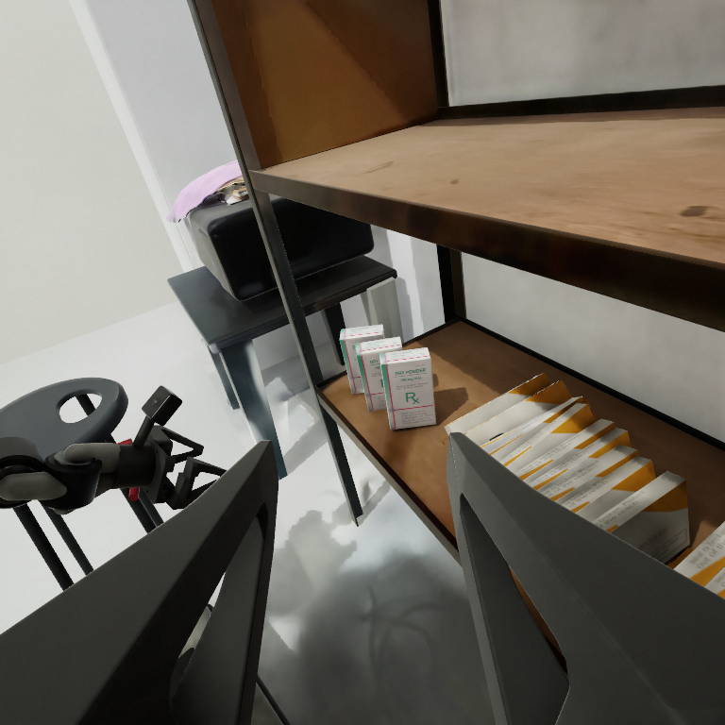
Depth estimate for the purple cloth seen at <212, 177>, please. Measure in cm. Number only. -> 101
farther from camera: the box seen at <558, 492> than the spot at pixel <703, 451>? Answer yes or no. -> No.
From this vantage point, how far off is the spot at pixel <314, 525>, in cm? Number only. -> 101
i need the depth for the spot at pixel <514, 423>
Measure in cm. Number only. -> 55
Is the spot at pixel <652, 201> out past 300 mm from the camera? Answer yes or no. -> No.
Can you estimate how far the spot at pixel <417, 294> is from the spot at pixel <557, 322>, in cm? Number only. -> 40
